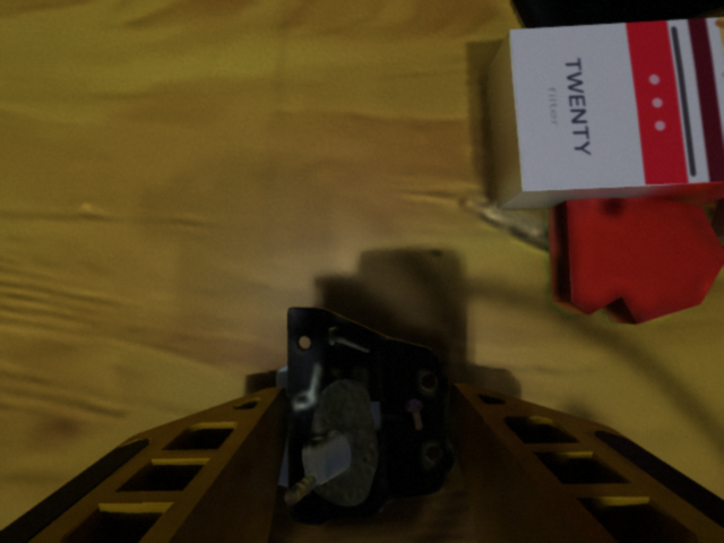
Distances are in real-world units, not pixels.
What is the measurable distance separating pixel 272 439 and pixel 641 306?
136 mm

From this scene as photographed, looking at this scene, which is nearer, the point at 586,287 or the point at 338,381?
the point at 338,381

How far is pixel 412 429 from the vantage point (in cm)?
9.2

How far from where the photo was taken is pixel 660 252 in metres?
0.117

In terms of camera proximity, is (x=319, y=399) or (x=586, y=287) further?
(x=586, y=287)

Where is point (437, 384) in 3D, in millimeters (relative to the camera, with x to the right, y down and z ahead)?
(23, 34, 93)

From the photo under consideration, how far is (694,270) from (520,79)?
9.8 centimetres

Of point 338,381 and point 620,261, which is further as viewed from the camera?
point 620,261

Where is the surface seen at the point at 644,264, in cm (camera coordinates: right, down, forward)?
(10.7, -0.3, 11.6)

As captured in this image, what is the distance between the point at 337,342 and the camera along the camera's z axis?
0.094 m

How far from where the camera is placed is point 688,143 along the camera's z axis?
0.106 m

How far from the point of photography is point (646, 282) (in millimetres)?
116

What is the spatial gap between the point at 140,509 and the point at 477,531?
7.3cm

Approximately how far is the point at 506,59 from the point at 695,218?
96 mm

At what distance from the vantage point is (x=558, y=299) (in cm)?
12.2

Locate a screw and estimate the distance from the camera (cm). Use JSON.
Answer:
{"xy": [341, 338], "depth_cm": 9.0}

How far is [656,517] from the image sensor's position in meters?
0.045

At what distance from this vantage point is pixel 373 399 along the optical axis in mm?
93
